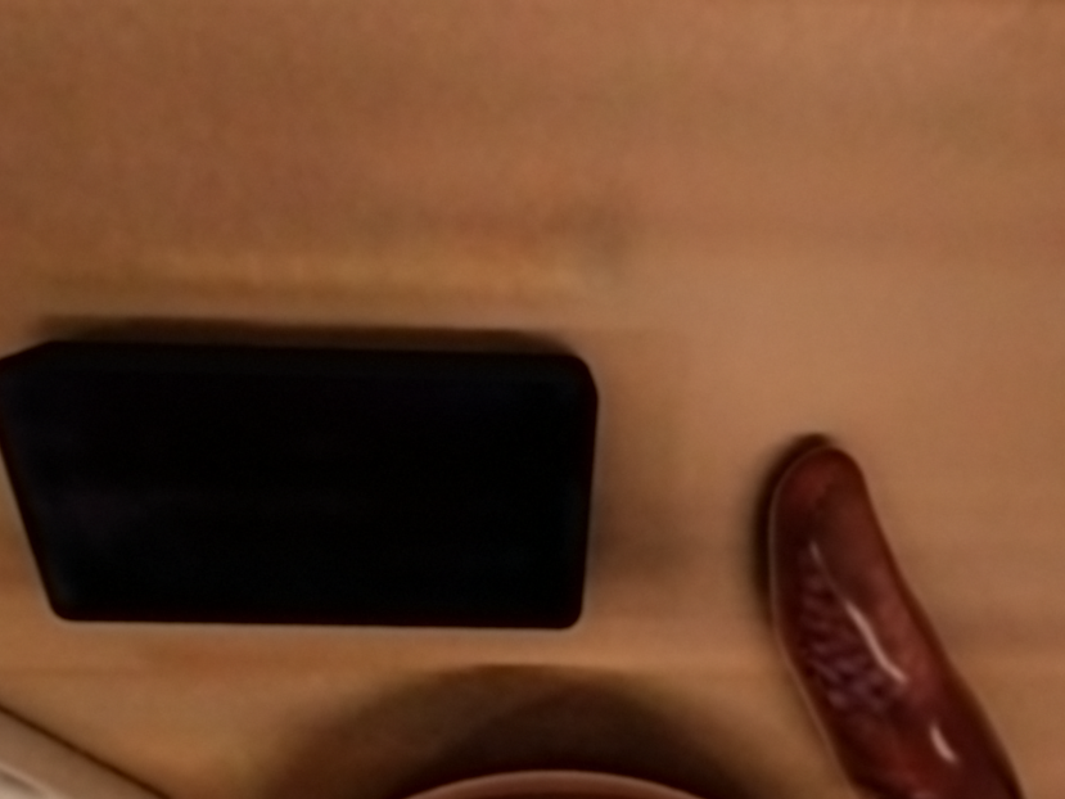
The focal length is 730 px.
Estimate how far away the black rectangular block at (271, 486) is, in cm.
16.3
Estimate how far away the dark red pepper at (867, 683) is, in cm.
18.5
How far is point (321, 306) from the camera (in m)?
0.174
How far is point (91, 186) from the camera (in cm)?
16.3
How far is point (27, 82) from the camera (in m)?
0.154
